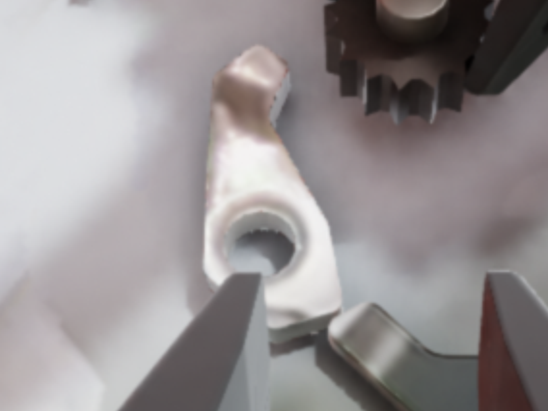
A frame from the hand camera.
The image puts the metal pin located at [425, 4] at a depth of 21.0 centimetres.
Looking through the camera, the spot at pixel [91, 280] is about 24.0 centimetres away.
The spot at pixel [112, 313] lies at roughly 23.7 centimetres from the camera.
